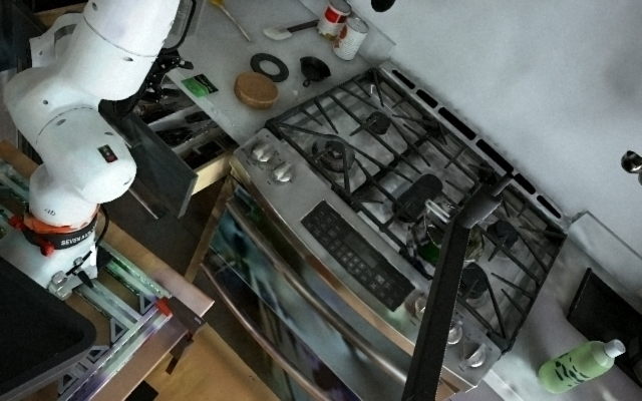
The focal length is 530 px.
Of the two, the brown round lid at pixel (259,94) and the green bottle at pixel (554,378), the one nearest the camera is the green bottle.
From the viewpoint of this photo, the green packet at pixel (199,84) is 1.34 m away.
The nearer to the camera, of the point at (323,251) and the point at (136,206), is the point at (323,251).
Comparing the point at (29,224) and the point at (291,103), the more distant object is the point at (291,103).
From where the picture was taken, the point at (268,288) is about 1.47 m away.
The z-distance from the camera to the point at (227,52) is 1.47 m.
